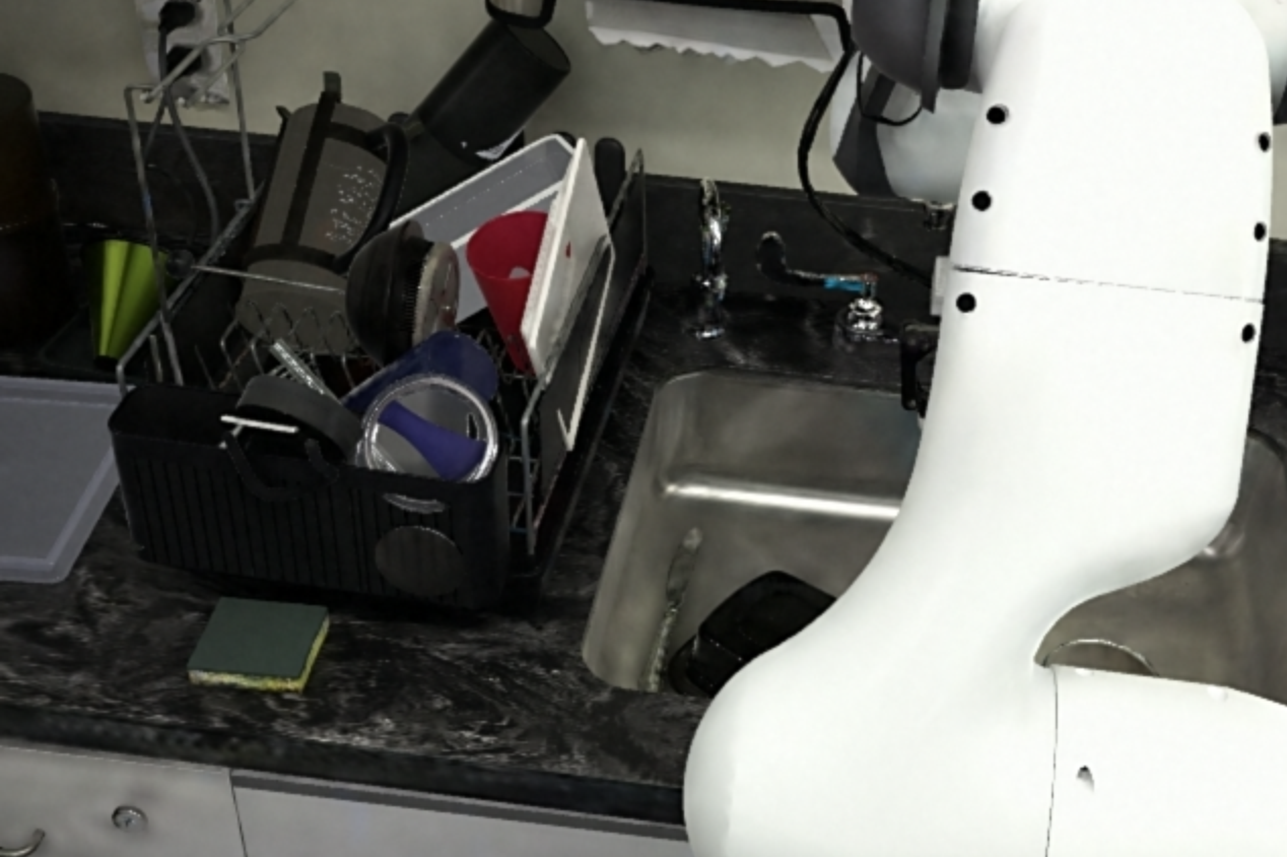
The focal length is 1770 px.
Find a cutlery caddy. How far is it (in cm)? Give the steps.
Location: (159, 431)
Edges: (116, 466), (509, 523)
Size in the image = sqrt((509 - 116)**2 + (523 - 466)**2) = 397 px
True size ~ 25.9 cm
Distance = focal length * true size / size in the image = 1770 * 25.9 / 397 = 115.5 cm
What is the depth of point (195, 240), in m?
1.641
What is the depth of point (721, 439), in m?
1.578
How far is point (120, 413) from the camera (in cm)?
117.0
